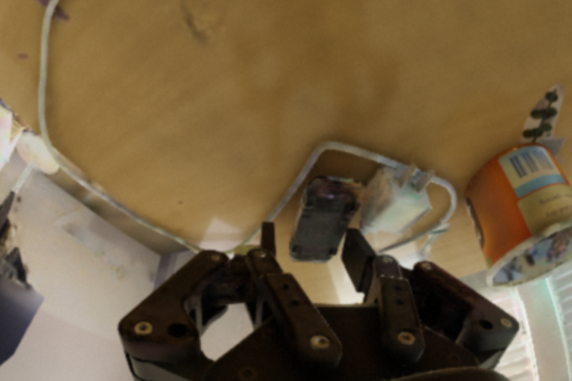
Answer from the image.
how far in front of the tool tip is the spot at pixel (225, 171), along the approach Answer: 0.5 inches
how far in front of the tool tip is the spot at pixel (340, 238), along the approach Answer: 0.3 inches
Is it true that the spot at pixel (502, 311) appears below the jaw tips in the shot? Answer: yep
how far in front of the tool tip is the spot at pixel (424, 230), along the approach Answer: 1.2 inches
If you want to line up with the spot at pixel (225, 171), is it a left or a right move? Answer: left
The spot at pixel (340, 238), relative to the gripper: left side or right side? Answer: right
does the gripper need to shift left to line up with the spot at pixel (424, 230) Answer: nope
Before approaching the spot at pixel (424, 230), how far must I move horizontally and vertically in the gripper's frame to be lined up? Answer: right by 3.8 inches; down by 0.5 inches
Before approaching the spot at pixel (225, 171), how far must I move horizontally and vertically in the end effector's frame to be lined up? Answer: left by 1.9 inches; up by 1.5 inches
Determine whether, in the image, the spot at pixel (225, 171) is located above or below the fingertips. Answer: above
